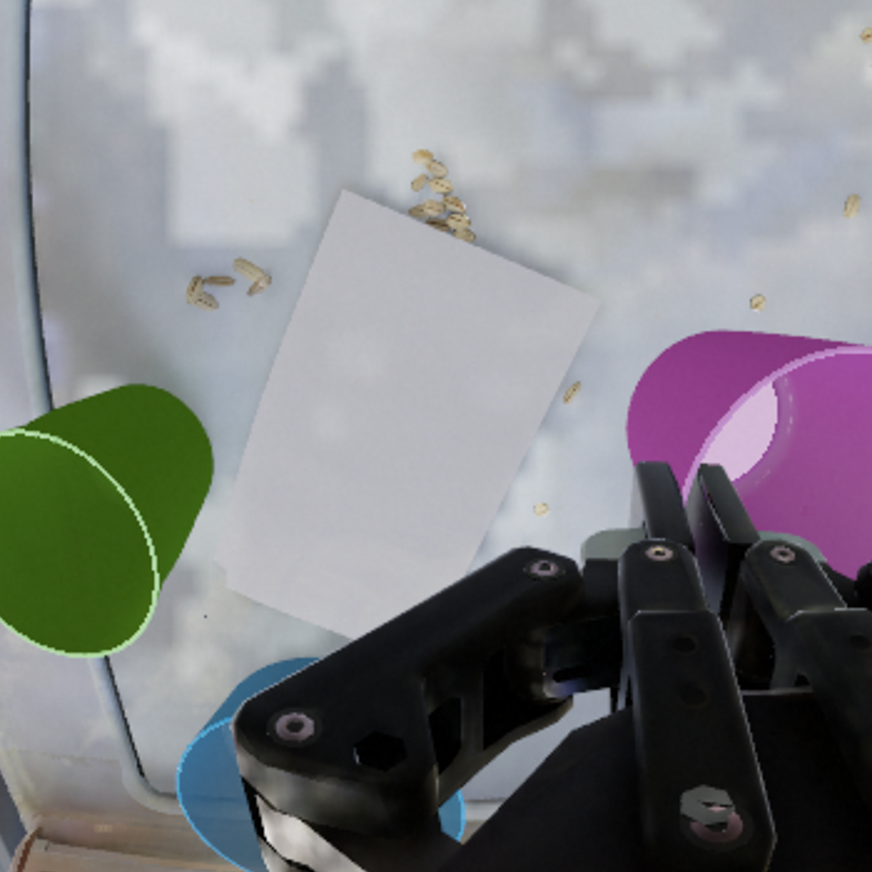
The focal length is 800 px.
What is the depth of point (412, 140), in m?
0.26
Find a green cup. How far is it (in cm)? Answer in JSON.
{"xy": [133, 459], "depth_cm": 21.9}
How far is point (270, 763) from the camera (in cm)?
7.7
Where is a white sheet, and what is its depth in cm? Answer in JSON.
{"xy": [362, 409], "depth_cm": 28.8}
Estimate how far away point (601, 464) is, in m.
0.30
